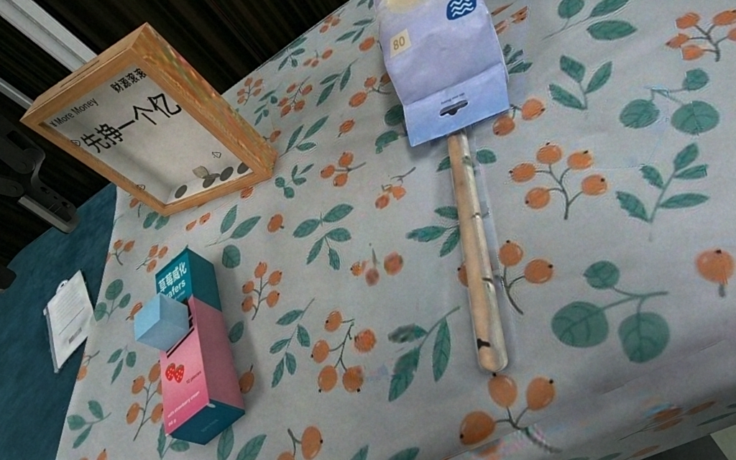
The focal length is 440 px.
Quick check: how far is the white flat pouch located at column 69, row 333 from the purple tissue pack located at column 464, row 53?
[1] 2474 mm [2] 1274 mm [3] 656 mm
[3]
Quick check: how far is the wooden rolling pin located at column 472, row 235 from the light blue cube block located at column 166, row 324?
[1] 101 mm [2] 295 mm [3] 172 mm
[2]
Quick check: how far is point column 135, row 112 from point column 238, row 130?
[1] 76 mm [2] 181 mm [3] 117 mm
[3]
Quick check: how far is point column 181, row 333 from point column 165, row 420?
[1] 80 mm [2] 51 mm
[1]
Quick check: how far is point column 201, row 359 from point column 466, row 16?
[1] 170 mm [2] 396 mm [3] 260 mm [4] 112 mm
[2]
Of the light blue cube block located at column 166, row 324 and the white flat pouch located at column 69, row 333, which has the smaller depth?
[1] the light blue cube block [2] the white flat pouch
[1]
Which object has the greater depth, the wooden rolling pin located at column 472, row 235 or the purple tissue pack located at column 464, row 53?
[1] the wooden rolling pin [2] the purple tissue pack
[2]
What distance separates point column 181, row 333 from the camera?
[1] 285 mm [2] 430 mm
[2]
